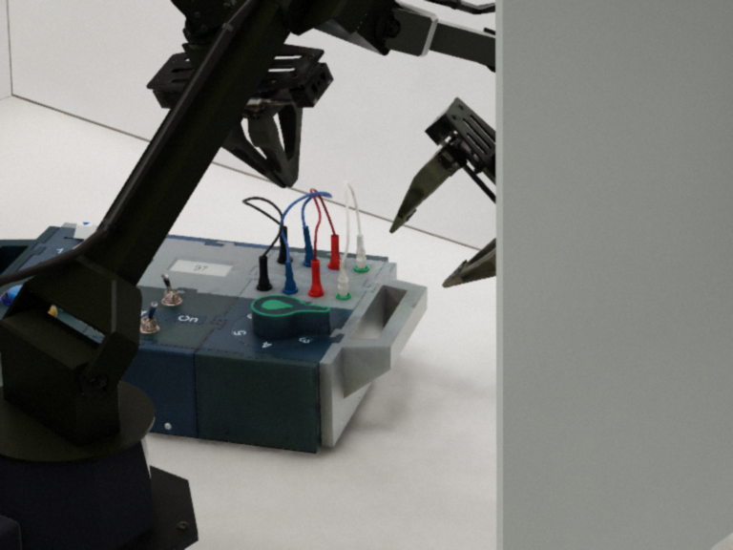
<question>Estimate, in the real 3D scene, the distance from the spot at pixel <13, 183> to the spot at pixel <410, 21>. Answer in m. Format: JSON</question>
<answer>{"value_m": 0.91}</answer>
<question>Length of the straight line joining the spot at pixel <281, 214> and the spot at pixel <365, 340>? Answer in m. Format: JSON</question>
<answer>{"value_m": 0.14}</answer>
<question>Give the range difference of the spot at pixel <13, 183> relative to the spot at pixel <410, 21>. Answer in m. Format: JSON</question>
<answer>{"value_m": 0.82}</answer>
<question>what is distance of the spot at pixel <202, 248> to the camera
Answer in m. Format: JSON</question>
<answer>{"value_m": 2.01}</answer>
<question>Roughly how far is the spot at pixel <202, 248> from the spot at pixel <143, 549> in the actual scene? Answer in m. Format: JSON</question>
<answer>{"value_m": 0.54}</answer>
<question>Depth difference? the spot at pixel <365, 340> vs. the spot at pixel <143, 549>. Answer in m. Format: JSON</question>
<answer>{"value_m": 0.33}</answer>
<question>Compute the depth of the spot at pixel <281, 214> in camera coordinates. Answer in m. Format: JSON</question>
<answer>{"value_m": 1.91}</answer>
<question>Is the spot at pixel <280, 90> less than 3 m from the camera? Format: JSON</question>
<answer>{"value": true}</answer>
